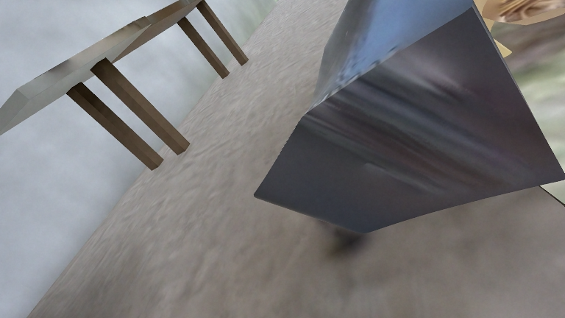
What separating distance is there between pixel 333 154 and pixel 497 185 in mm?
134

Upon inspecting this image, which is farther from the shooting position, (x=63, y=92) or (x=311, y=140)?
(x=63, y=92)

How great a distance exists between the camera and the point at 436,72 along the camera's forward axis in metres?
0.18

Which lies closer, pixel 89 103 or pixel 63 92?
pixel 63 92

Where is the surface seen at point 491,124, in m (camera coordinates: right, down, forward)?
(0.138, -0.023, 0.204)

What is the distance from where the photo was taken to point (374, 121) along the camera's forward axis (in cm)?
20.5

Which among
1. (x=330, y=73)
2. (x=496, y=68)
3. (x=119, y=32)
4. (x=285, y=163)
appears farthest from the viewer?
(x=119, y=32)

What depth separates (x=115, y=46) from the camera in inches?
33.22

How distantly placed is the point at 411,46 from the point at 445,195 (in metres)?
0.14

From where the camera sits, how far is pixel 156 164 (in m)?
1.06

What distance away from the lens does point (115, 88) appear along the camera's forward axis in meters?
0.90

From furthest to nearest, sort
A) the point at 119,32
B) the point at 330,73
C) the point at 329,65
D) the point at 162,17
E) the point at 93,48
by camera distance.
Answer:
the point at 162,17
the point at 119,32
the point at 93,48
the point at 329,65
the point at 330,73

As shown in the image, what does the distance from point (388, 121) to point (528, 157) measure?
0.11 m

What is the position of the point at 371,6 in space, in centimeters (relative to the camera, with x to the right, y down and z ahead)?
(6.9, -11.8, 23.9)

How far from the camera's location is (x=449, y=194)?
257 millimetres

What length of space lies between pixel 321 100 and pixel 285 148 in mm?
44

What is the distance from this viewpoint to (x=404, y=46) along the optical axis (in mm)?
176

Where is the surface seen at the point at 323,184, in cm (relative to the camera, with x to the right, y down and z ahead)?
(3.3, 2.1, 25.1)

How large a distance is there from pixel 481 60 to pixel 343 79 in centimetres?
7.9

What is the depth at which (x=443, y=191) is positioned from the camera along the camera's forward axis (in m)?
0.25

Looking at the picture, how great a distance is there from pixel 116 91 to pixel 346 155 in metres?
0.88

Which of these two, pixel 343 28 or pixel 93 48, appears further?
pixel 93 48

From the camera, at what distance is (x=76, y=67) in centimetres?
74.3
